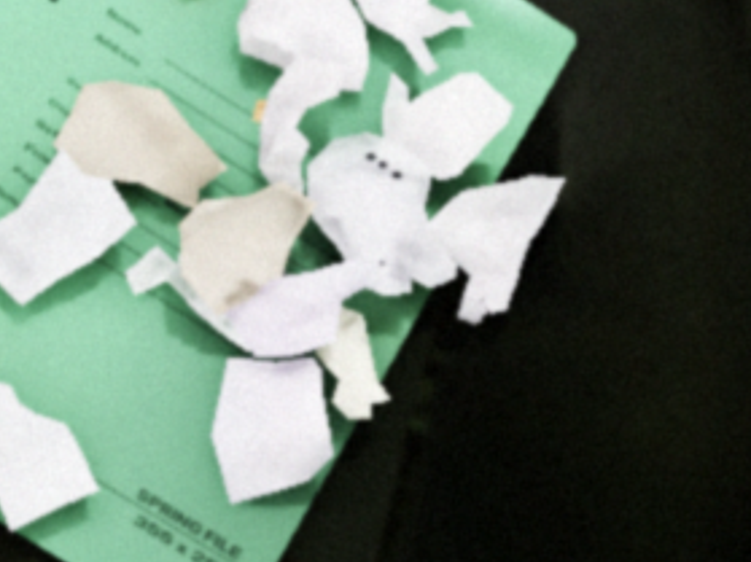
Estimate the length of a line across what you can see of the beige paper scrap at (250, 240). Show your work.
True size: about 4.5 cm
Edges: (213, 199), (282, 276)
Size in the image = sqrt((282 - 213)^2 + (276 - 199)^2) = 103 px
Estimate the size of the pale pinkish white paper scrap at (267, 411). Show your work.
True size: about 5.8 cm
Edges: (259, 360), (280, 489)
Size in the image = sqrt((280 - 259)^2 + (489 - 360)^2) = 131 px
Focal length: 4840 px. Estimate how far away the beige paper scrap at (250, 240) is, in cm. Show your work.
Distance from the camera = focal length * true size / size in the image = 4840 * 4.5 / 103 = 211.5 cm
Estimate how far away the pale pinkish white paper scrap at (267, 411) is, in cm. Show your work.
Distance from the camera = focal length * true size / size in the image = 4840 * 5.8 / 131 = 214.3 cm
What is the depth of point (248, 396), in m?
2.095
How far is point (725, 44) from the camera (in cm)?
222.9
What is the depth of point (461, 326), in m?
2.148
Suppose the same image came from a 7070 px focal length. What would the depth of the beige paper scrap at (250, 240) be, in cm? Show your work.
Distance from the camera = focal length * true size / size in the image = 7070 * 4.5 / 103 = 308.9 cm
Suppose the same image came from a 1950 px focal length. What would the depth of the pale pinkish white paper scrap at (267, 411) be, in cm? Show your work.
Distance from the camera = focal length * true size / size in the image = 1950 * 5.8 / 131 = 86.3 cm
